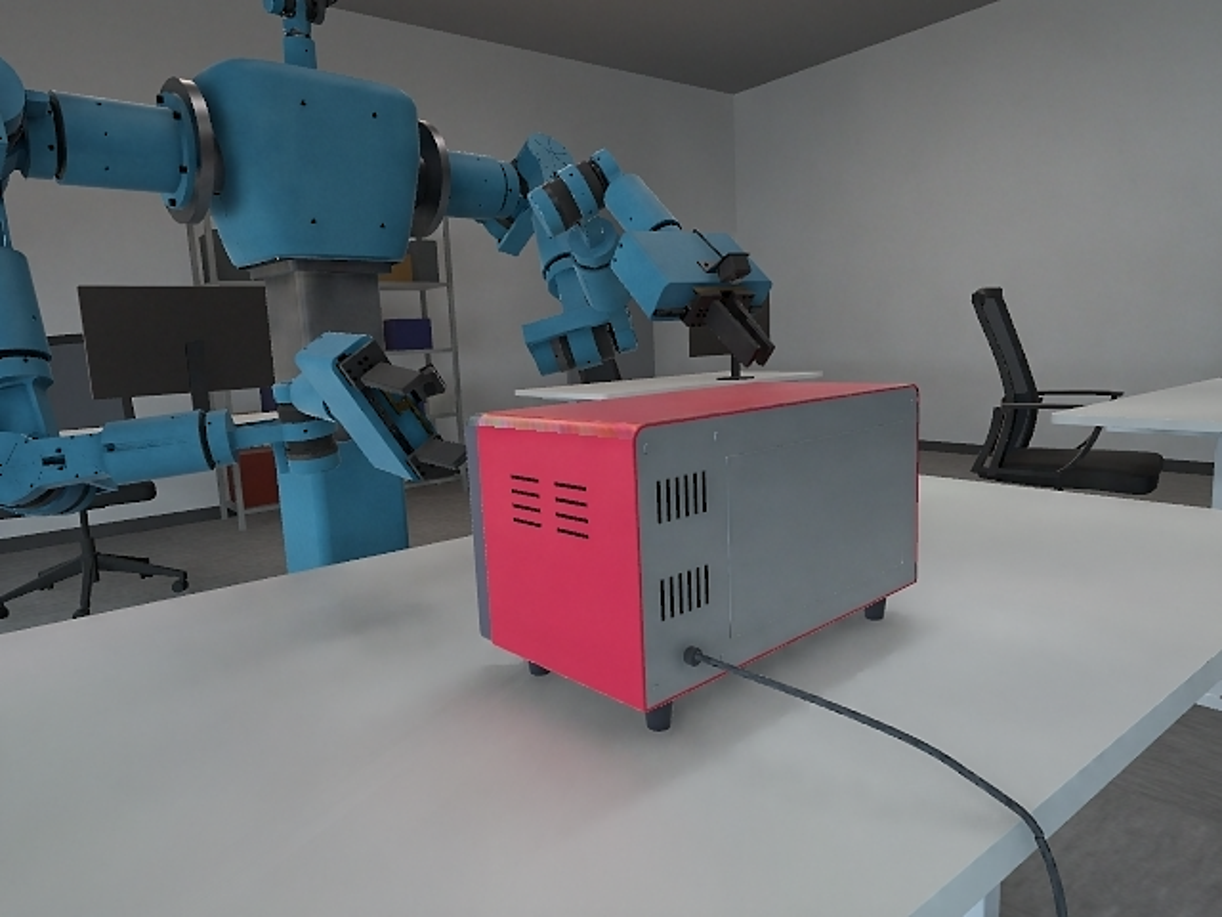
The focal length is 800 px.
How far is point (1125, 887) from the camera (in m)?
1.382
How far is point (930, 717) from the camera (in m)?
0.517
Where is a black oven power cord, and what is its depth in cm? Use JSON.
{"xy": [854, 715], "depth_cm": 43.4}
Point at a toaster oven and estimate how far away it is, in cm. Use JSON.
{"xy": [600, 568], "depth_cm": 49.0}
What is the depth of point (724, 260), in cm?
75.7
